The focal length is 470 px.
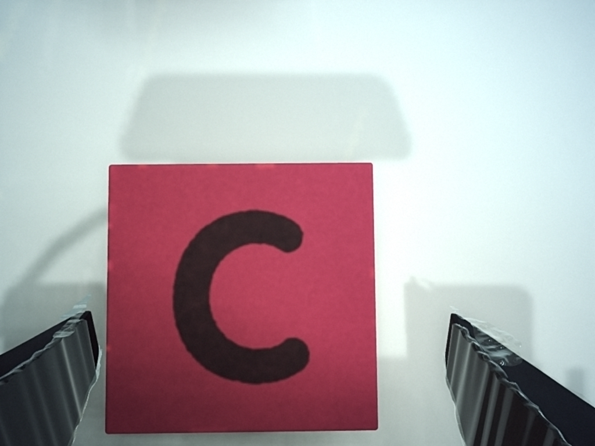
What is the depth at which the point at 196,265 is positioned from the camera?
8.7cm

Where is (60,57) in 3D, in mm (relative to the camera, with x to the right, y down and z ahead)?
(-71, -50, 141)

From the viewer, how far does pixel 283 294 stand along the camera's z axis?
0.087 metres

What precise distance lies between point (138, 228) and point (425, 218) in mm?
85

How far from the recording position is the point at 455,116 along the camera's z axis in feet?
0.463

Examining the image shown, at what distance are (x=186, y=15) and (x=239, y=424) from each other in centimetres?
11.7

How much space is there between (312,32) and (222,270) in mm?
88

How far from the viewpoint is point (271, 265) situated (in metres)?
0.087

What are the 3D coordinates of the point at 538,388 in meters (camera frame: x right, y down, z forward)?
(0.037, 0.025, 0.072)

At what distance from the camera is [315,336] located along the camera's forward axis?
0.087 m

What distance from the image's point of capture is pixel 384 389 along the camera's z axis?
0.447ft

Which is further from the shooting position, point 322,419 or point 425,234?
point 425,234

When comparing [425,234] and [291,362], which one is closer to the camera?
[291,362]

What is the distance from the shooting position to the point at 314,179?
8.8 centimetres

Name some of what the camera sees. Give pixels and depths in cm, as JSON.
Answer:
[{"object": "red letter block", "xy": [243, 270], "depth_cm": 8.7}]

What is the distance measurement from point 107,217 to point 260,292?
0.238ft

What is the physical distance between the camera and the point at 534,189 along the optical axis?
0.459 ft
